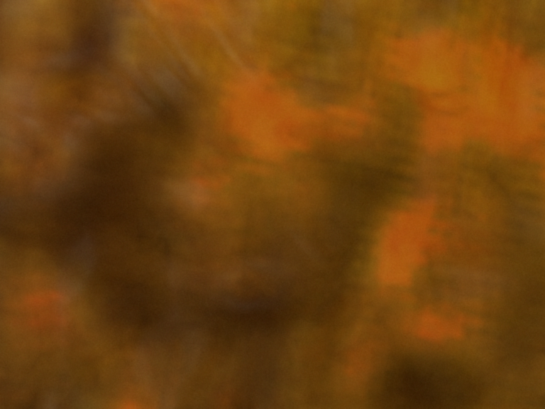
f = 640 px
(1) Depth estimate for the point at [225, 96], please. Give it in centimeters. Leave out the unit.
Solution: 7.2
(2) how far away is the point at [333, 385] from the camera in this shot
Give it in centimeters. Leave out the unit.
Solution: 7.8
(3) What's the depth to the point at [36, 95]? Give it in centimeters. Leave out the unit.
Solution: 7.2
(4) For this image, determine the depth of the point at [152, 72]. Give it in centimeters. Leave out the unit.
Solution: 7.2
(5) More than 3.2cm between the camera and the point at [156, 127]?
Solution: yes
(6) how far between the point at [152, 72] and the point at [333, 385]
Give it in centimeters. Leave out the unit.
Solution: 4.3
